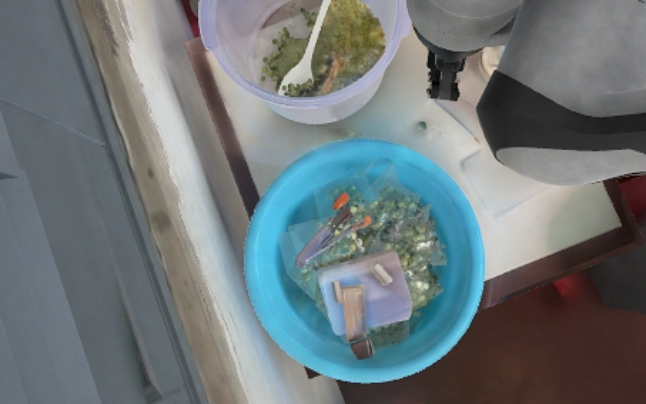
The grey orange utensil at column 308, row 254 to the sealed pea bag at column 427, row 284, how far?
about 13.1 centimetres
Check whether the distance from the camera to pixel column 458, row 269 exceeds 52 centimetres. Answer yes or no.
yes
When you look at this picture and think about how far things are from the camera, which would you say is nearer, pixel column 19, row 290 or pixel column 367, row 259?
pixel column 19, row 290
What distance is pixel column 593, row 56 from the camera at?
about 43.4 centimetres
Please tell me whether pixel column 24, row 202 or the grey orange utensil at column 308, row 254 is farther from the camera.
the grey orange utensil at column 308, row 254
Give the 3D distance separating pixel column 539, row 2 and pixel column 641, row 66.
about 7.2 centimetres
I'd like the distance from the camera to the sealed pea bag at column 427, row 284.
about 81.7 centimetres
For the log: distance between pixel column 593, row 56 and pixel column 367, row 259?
about 41.8 centimetres
